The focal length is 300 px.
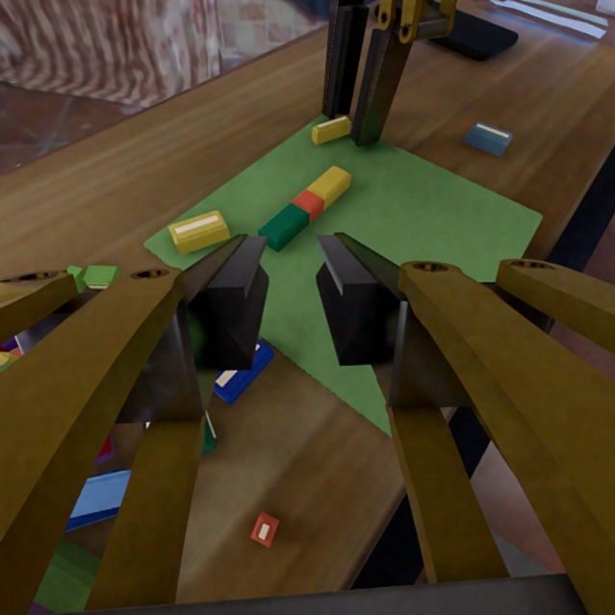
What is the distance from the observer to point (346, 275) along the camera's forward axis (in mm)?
68

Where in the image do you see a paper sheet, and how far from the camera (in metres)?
(595, 32), 0.388 metres

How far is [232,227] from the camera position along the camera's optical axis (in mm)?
198

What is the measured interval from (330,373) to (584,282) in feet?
0.389

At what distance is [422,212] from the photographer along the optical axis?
0.690 feet

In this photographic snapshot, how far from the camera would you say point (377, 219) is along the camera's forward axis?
0.205 m

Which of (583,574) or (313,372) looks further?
(313,372)

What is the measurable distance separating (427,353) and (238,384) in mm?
105

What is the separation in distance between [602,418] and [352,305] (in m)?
0.047

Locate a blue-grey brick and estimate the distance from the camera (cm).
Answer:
[489,135], 24.1 cm

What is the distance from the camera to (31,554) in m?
0.014

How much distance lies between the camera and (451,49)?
1.098ft

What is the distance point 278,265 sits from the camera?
0.184 m

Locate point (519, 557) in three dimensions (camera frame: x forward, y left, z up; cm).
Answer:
(47.4, -33.4, -39.4)

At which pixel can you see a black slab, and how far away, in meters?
(487, 40), 0.331 meters

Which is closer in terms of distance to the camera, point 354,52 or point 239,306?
point 239,306

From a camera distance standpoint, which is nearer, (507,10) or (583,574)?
(583,574)

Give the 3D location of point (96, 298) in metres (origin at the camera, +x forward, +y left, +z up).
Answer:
(0.039, 0.027, 0.001)

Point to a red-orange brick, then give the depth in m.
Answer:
[265,527], 0.113 m

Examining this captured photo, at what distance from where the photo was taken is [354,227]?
0.201 metres

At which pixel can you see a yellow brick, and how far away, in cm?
(200, 226), 18.1 cm

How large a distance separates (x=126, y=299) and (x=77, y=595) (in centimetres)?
12.6
